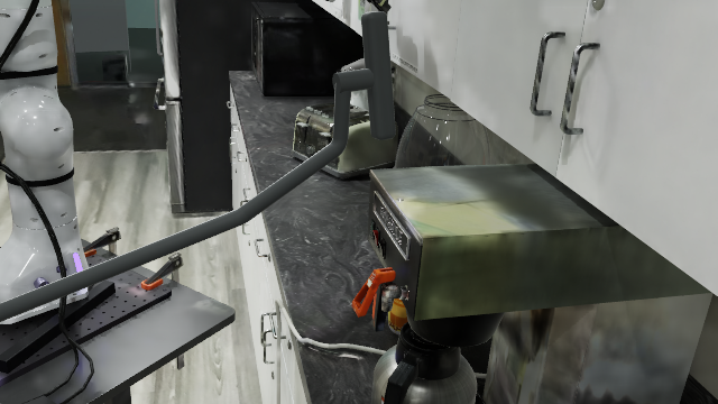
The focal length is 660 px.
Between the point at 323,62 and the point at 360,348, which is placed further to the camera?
the point at 323,62

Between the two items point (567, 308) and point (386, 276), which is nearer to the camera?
point (386, 276)

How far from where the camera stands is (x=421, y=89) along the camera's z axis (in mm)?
2332

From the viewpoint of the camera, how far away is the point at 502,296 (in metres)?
0.781

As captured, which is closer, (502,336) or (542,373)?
(542,373)

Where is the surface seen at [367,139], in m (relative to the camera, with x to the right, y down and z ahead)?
(0.027, -0.197, 2.099)

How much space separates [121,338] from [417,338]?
0.569m

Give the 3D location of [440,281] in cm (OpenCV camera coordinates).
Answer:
(9.2, 9.0, 75.1)

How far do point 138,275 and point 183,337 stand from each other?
0.792 feet

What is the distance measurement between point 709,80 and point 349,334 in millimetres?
876

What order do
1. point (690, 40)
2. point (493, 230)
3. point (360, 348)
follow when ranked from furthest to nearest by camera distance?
point (360, 348), point (493, 230), point (690, 40)

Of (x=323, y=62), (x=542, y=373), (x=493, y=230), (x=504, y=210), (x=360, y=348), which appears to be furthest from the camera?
(x=323, y=62)

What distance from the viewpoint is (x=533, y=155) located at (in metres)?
0.919

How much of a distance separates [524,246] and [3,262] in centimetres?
93.8

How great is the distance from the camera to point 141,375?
1.140 m

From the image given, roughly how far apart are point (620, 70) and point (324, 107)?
1.591 m

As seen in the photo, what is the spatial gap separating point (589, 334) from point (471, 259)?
0.709 feet

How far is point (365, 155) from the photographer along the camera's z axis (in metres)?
2.113

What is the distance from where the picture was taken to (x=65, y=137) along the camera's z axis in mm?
1103

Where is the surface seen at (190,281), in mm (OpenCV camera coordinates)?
(-784, 367, 3077)

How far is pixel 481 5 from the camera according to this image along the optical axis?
3.498 ft

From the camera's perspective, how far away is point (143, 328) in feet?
4.107

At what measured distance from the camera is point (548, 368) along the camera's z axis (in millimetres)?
888
